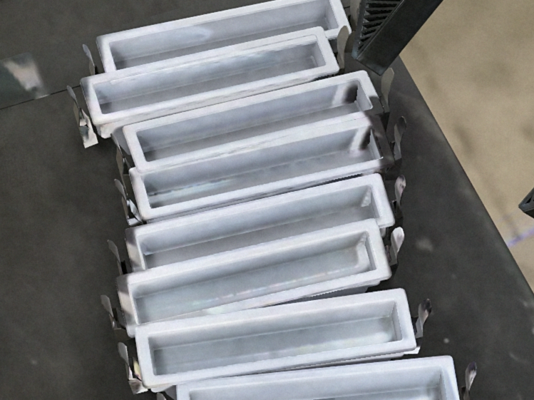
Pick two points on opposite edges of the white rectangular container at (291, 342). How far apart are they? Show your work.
Actual size ≈ 15.1 cm
Opposite edges: (125, 366), (424, 324)
Size in pixels = √((424 - 125)² + (366 - 324)²) = 302 px
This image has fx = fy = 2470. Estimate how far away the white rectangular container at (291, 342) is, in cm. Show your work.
Distance = focal length · actual size / size in pixels = 2470 · 15.1 / 302 = 123.5 cm
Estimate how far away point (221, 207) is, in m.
1.282
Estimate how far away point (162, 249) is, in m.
1.286
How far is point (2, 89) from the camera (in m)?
1.384
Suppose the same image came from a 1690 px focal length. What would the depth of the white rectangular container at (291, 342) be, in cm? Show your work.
Distance = focal length · actual size / size in pixels = 1690 · 15.1 / 302 = 84.5 cm
